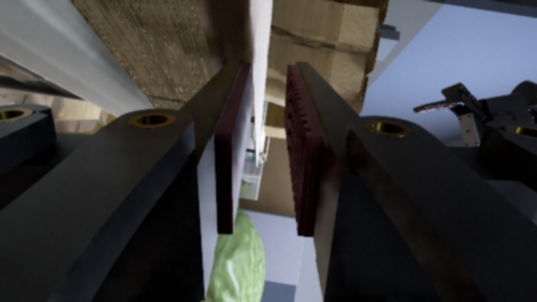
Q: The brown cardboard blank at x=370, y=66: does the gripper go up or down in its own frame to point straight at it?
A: down
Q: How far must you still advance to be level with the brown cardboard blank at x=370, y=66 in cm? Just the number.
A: 26
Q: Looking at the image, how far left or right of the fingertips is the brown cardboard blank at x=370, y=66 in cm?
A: 11 to the right
